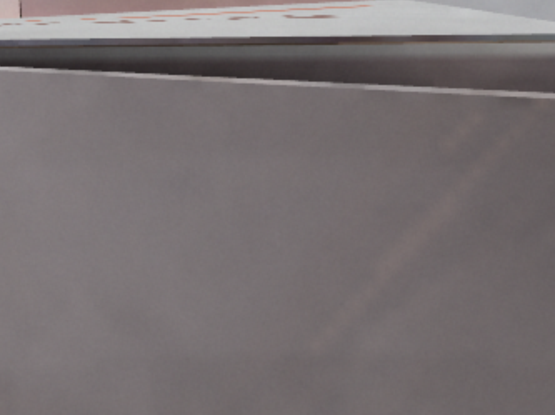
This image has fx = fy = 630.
Prompt: Distance between point 245,0 and point 327,400 please
Use m. Answer in JSON.
Response: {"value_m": 0.121}

Prompt: Is point 149,59 less than 0.03 m out from the lens? Answer in JSON.
Response: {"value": false}

Prompt: What's the spatial distance between point 377,119 and point 274,220? Use m. Answer in JSON.
Response: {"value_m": 0.007}

